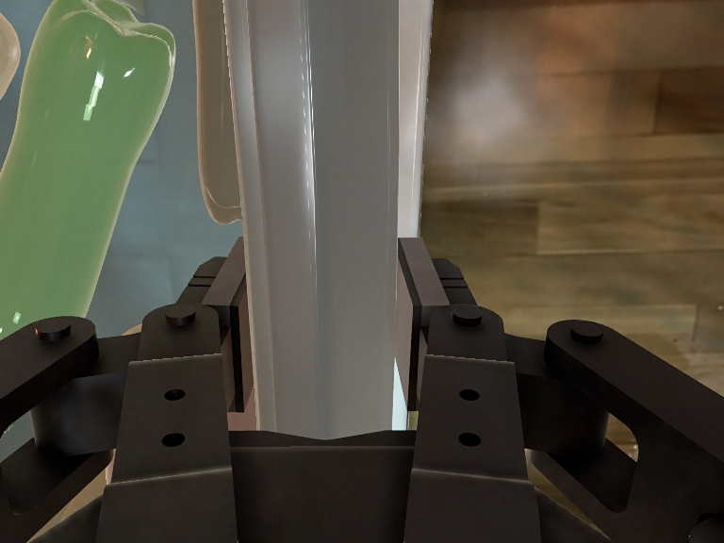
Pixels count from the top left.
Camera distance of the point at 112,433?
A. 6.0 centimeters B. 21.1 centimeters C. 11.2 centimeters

C.

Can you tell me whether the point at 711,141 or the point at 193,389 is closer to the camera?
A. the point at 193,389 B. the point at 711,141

A.

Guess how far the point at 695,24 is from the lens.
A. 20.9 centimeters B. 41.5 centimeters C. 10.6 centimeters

B.

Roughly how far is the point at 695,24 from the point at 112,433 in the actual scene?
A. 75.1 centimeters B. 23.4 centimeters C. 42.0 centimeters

C.

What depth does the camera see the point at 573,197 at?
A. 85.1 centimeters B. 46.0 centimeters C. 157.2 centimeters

B.

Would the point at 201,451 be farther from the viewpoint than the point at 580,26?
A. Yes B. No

B.

